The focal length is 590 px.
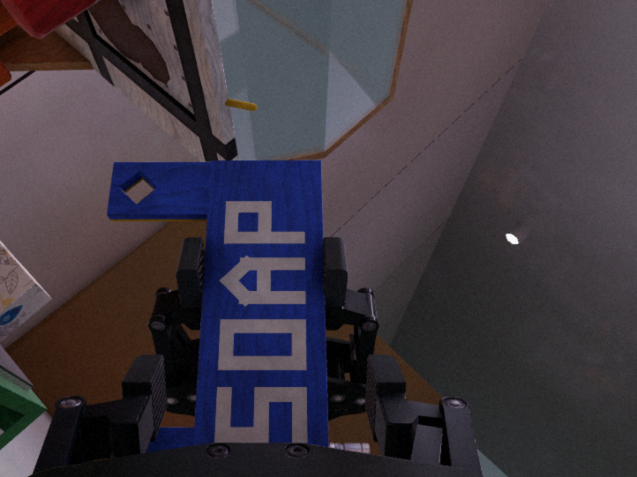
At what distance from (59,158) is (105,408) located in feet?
2.42

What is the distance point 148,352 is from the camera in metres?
1.02

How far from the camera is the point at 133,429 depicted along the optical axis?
138mm

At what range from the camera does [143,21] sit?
0.32 metres

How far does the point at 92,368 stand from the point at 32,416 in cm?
52.2

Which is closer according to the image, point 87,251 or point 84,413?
point 84,413

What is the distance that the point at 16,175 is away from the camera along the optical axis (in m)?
0.76

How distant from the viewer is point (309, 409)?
7.55 inches

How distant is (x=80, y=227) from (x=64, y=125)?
211 mm

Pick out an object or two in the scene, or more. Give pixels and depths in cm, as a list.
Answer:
- red cylinder (35, 5): 26.7 cm
- sign (241, 395): 19.3 cm

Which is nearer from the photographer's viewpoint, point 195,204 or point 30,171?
point 195,204

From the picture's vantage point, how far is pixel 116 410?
143mm

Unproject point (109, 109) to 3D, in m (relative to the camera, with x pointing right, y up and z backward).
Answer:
(-0.292, 0.179, -0.816)

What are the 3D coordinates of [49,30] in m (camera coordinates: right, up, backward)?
(-0.129, 0.100, -0.281)

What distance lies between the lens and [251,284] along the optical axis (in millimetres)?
211

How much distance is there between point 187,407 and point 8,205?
658mm

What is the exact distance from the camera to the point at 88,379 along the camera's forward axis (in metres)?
0.97

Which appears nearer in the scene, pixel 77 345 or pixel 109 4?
pixel 109 4
